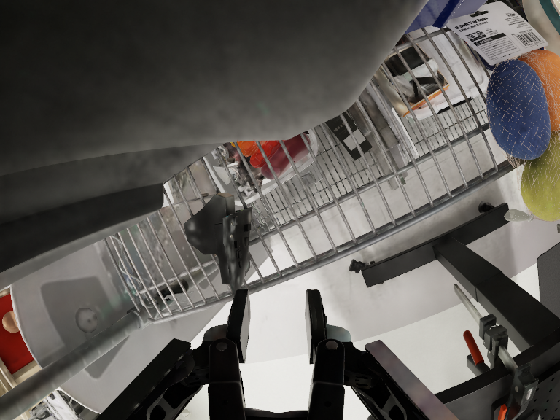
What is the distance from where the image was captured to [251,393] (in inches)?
47.23

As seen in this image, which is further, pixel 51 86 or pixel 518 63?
pixel 518 63

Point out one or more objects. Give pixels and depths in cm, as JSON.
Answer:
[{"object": "dark grey bracket", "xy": [215, 217], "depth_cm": 24.1}]

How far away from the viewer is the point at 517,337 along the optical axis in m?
0.280

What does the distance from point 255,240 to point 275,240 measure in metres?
0.779

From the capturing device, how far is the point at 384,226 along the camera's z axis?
24.4 cm

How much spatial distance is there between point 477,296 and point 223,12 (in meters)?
0.668

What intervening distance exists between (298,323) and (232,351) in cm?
105.9

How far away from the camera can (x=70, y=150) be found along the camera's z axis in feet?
0.136

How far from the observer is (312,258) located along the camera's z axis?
266mm

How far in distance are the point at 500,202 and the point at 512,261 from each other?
0.273 m

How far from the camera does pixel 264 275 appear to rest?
41.98 inches

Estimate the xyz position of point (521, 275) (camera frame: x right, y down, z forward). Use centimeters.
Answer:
(106.6, 29.1, 79.1)

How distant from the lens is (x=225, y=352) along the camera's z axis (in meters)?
0.099

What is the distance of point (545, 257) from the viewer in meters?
0.740

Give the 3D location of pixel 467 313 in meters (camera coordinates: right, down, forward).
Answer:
(0.808, 0.449, 0.878)

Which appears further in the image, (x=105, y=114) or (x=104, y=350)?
(x=104, y=350)

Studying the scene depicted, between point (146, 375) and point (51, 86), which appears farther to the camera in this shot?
point (146, 375)
